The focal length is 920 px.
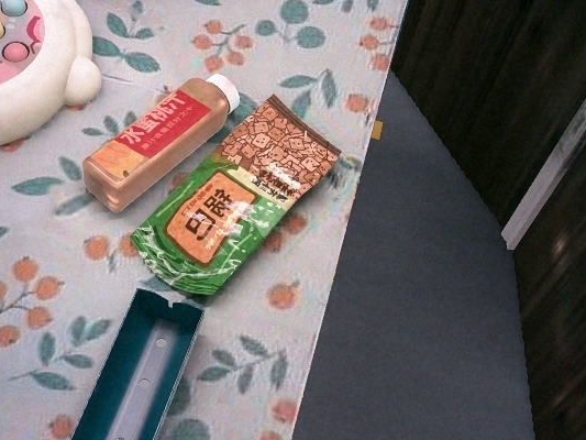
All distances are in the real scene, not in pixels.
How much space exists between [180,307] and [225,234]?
0.08 meters

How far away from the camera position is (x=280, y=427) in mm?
735

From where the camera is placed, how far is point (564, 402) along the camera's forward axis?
1.41 meters

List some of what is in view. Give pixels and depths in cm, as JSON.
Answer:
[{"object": "brown drink bottle", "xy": [166, 123], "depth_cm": 81.7}, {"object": "dark teal case", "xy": [125, 360], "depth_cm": 73.8}]

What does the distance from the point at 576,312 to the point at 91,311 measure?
870 millimetres

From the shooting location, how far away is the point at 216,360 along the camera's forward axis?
29.79 inches

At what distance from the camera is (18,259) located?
30.73 inches

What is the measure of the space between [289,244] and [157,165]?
13.6 centimetres

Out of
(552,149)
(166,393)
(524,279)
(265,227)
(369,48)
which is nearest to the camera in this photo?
(166,393)

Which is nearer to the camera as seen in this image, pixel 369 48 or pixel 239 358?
pixel 239 358

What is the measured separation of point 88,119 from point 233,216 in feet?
0.59

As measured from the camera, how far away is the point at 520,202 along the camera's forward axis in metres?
1.63

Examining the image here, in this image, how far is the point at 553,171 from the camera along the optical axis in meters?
1.51

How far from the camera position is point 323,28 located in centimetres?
95.8

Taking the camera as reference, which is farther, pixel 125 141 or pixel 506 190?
pixel 506 190

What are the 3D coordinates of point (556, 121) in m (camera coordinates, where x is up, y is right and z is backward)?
(0.156, 0.419, -1.476)

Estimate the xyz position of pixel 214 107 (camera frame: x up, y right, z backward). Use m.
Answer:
(0.102, -0.071, -0.835)

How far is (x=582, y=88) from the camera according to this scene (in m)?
1.39
